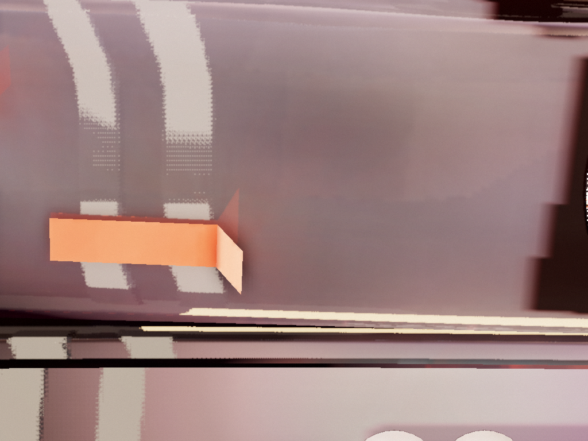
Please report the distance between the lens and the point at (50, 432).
70.9 centimetres
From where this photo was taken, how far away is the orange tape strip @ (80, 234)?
61.8 centimetres
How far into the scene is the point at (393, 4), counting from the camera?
58.5 centimetres
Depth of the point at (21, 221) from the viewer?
61.9 centimetres
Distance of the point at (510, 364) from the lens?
72.6 centimetres
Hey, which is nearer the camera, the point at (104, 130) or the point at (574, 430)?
the point at (104, 130)
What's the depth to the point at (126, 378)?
70.8 centimetres
